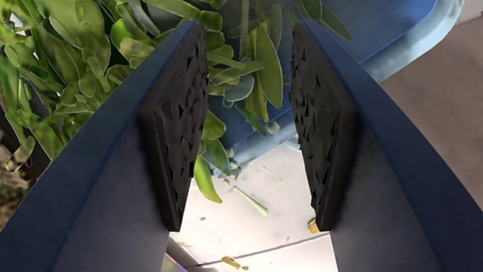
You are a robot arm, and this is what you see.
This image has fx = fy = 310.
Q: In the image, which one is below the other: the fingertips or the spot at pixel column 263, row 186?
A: The spot at pixel column 263, row 186.
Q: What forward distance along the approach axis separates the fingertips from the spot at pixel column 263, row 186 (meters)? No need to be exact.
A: 0.07 m.
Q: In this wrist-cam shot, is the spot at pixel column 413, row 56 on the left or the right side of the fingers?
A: Right.
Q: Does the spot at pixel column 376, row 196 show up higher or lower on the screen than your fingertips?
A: Lower.
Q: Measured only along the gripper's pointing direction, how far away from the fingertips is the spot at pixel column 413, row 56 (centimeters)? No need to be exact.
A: 5 cm.
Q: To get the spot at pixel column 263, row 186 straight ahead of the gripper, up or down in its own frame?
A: Down.
